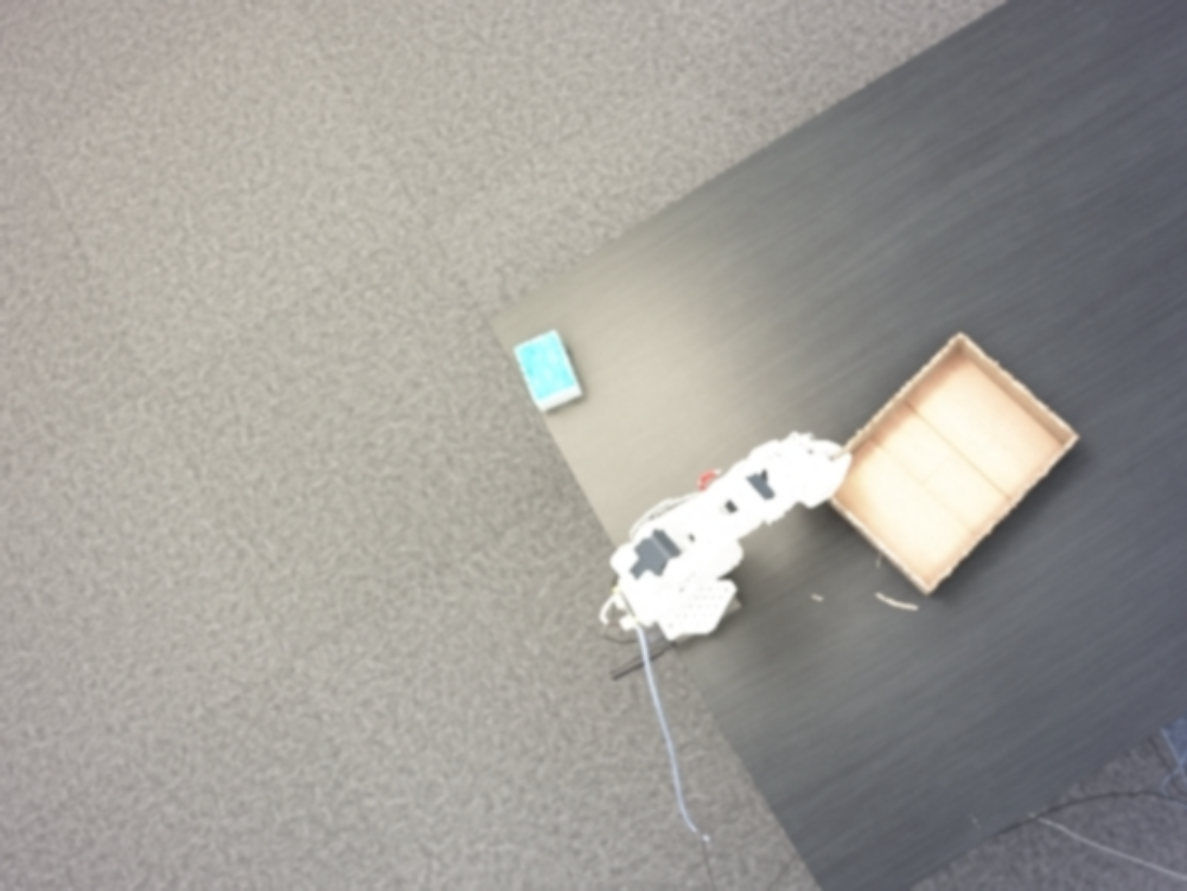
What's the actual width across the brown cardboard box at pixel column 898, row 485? Approximately 23 centimeters
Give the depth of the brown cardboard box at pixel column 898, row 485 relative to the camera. Approximately 138 centimeters
